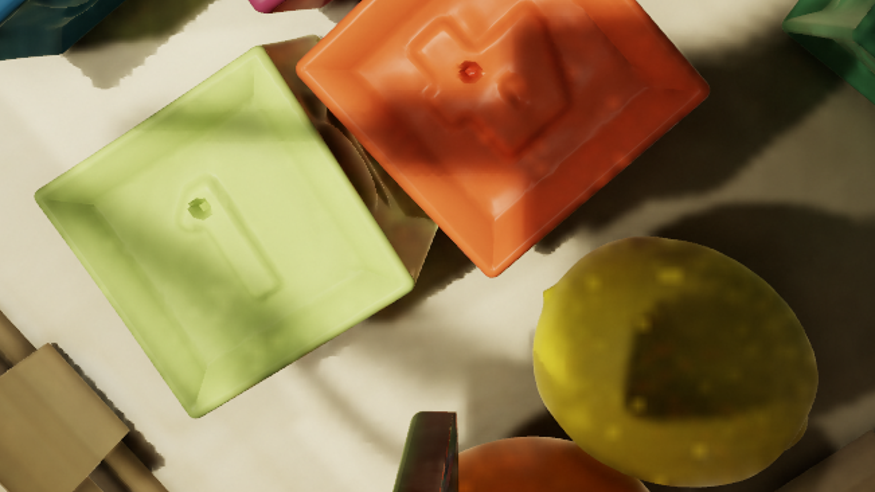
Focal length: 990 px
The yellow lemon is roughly 6 centimetres across.
